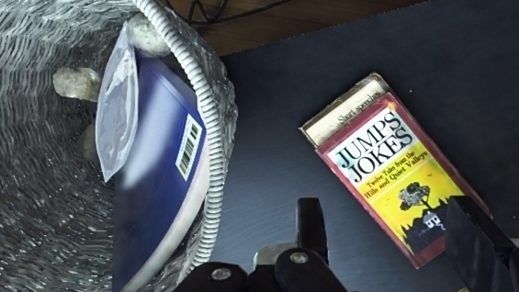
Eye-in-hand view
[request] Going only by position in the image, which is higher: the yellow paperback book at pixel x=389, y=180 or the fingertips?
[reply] the yellow paperback book at pixel x=389, y=180
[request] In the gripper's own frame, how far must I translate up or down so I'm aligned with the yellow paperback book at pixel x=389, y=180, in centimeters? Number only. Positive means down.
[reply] 11.7
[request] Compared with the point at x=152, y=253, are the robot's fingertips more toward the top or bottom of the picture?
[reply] top
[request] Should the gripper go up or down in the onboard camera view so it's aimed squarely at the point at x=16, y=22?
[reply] up
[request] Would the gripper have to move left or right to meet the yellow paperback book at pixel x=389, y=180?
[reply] right
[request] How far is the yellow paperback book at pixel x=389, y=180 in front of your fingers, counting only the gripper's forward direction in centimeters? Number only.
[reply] 35.0
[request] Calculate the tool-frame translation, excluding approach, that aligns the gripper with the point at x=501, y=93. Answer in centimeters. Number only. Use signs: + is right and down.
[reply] (20.3, 2.5)
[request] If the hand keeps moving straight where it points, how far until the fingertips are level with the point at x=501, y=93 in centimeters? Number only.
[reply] 37.6
